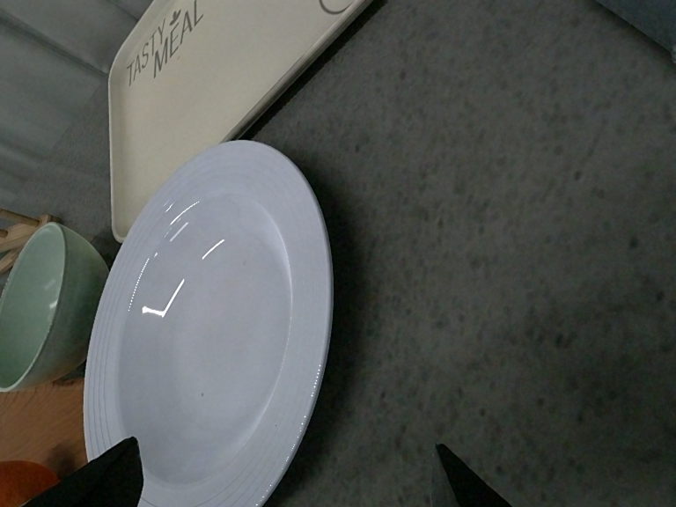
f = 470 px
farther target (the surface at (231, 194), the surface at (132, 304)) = The surface at (132, 304)
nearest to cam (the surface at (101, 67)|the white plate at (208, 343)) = The white plate at (208, 343)
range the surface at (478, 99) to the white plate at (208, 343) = 8 inches
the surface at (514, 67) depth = 8 inches
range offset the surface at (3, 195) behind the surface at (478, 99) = 23 inches
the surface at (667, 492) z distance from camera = 5 inches
